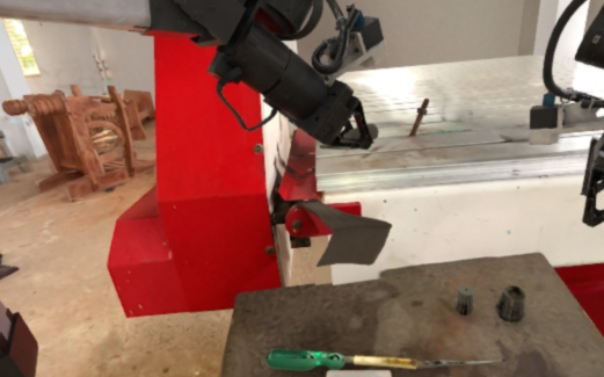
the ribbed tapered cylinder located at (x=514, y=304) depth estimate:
55 cm
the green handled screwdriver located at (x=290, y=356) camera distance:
56 cm
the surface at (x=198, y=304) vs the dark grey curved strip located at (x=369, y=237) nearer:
The dark grey curved strip located at (x=369, y=237)
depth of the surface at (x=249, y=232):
69 cm
